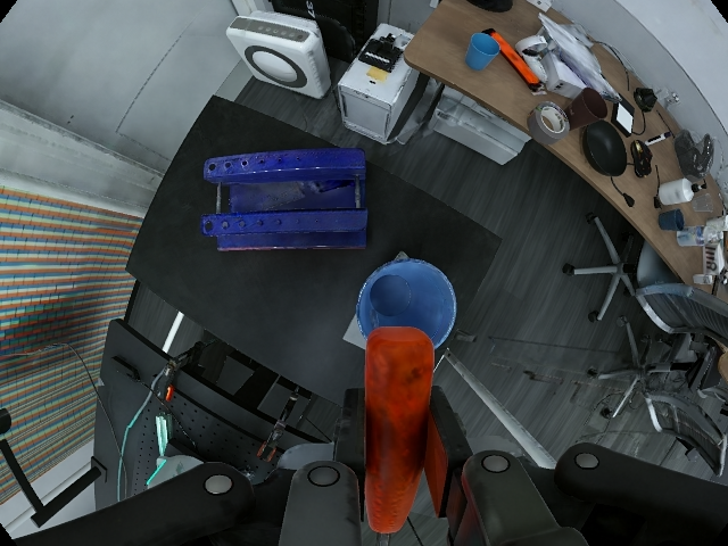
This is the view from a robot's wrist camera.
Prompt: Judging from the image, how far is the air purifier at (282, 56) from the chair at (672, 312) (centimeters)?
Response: 190.4 cm

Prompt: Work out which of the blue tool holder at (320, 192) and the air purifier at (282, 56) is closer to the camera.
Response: the blue tool holder

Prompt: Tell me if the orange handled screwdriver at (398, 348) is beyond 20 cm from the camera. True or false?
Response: false

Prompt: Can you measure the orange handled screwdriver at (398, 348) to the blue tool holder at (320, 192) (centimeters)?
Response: 35.1 cm

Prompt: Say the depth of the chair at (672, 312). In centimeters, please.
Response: 76.9 cm

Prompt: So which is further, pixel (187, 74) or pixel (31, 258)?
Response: pixel (187, 74)

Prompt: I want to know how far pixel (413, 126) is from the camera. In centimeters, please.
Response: 133.2 cm

